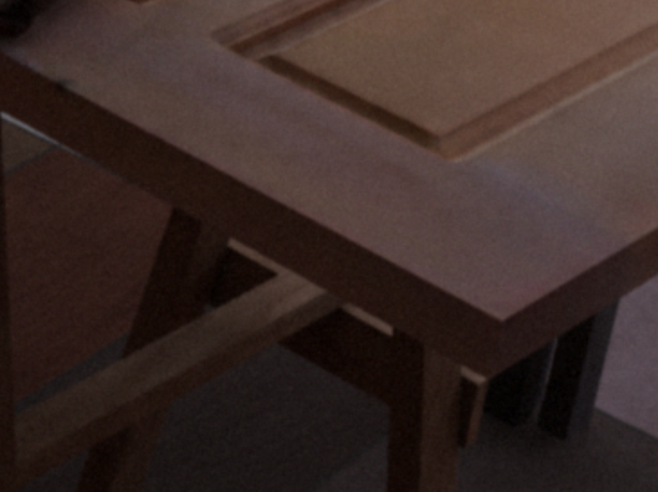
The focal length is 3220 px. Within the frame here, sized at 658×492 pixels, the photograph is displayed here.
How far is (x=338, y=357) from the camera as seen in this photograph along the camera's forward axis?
293.1cm

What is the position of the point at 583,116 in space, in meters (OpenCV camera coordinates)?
(0.166, -0.085, 2.112)

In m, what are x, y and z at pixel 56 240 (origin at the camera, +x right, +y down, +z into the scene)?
(-0.310, -0.006, 3.656)

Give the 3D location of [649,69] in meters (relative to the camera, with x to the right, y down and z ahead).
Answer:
(0.217, -0.120, 2.185)

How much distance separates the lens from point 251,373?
3.49 meters

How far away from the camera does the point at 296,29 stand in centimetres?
219.0

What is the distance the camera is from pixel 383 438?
3421 mm

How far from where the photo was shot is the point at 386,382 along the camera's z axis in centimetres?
290.5

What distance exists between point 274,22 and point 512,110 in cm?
17.5

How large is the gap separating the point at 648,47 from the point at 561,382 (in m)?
1.23

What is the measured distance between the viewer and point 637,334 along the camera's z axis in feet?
12.09

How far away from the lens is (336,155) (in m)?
2.01

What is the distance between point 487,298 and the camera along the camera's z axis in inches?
74.65

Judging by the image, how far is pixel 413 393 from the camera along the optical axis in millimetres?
2805
